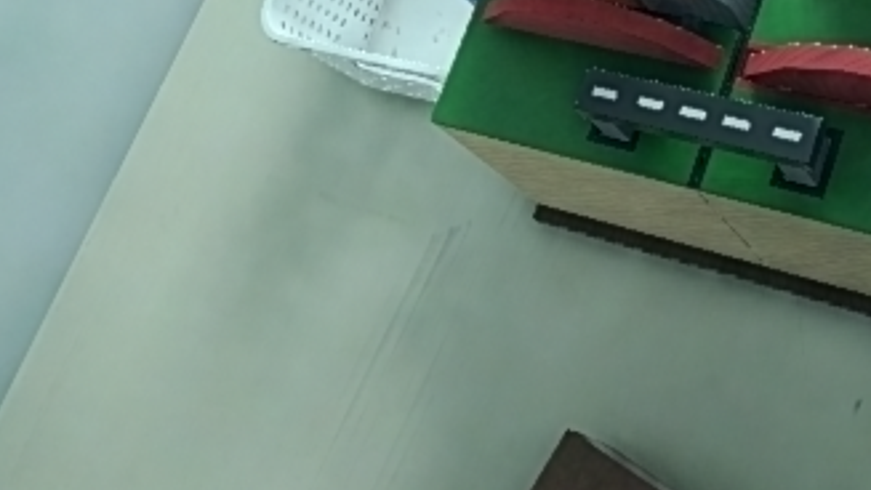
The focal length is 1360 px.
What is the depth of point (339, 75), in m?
0.786
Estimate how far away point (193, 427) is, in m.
0.737
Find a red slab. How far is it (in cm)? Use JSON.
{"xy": [800, 62], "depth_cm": 51.2}
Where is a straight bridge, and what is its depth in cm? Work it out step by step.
Pixel: (627, 105)
Opposite edges: (578, 94), (825, 154)
Apparent size = √((825 - 578)² + (154 - 94)²) = 254 px
True size ≈ 10.0 cm
Depth = focal length × true size / apparent size = 1360 × 10.0 / 254 = 53.5 cm
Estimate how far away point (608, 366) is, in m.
0.659
